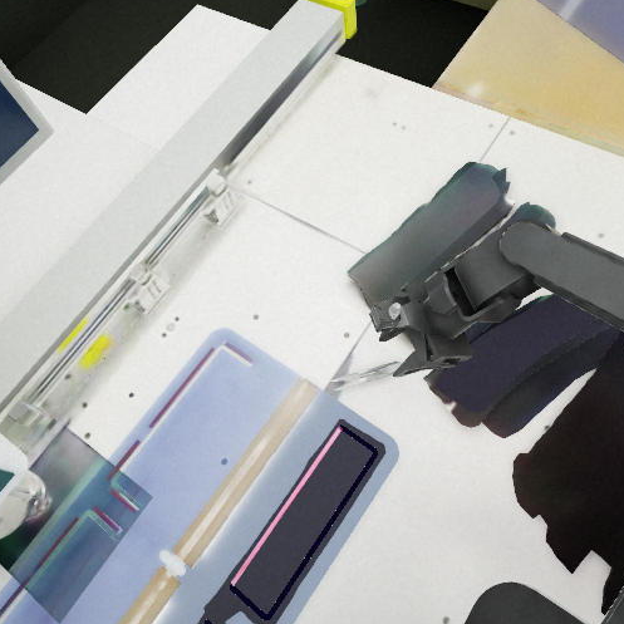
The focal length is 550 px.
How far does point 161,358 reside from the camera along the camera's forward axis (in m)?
0.89

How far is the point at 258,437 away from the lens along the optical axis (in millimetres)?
815

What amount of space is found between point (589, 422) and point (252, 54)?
0.87m

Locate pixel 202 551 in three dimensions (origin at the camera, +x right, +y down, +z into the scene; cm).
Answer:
(-14.9, 32.7, 75.8)

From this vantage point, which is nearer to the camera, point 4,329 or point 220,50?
point 4,329

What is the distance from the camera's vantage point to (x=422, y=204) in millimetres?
953

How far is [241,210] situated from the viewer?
39.33 inches

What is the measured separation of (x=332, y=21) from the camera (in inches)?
42.07

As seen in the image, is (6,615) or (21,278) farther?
(21,278)

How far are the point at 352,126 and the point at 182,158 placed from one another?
32.6 centimetres

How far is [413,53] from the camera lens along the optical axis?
7.358 feet

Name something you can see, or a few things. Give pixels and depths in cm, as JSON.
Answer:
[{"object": "blue tray", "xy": [289, 476], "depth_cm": 78.5}, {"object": "metal machine rail", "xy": [186, 201], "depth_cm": 94.0}]

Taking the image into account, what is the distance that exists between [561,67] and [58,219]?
1.01m

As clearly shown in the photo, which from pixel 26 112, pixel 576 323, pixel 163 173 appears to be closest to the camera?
pixel 26 112

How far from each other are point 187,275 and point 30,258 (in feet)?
1.03

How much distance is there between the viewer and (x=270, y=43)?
1066 mm

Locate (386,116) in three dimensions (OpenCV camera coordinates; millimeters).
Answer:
(141, -374, 1048)

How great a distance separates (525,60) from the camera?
1078 mm
